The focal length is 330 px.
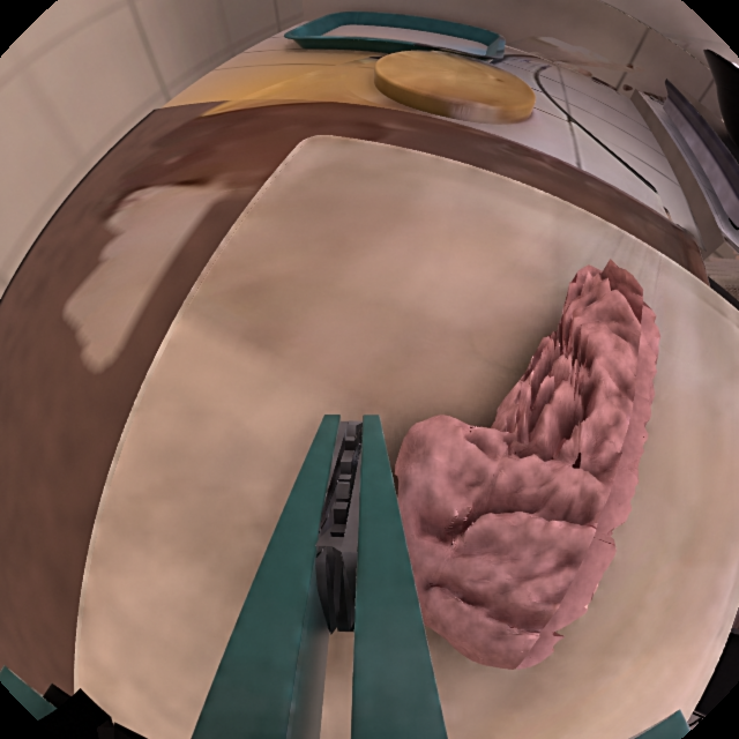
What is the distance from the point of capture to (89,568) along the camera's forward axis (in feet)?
0.29

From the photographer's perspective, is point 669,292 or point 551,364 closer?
point 551,364

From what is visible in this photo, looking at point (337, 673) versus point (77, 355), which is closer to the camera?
point (337, 673)

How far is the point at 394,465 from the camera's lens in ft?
0.35

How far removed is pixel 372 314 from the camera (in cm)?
12.4

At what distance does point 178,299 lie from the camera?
0.553 ft

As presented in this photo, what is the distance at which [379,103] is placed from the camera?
0.25 m

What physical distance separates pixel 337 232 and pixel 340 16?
0.63 metres

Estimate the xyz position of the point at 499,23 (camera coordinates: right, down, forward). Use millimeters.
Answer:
(230, -612, 326)

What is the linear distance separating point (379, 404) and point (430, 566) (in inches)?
2.22

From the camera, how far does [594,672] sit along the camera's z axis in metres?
0.07

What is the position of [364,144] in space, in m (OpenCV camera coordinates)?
(-0.003, -0.129, 0.161)

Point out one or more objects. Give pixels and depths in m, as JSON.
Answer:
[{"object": "teal basket", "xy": [323, 24], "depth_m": 0.348}, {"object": "round yellow chopping board", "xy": [471, 101], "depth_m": 0.222}]

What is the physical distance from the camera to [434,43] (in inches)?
13.24

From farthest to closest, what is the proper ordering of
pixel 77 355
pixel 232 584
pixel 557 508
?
1. pixel 77 355
2. pixel 232 584
3. pixel 557 508

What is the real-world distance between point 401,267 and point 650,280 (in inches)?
5.67

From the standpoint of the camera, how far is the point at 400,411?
112mm

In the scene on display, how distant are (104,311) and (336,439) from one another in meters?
0.20
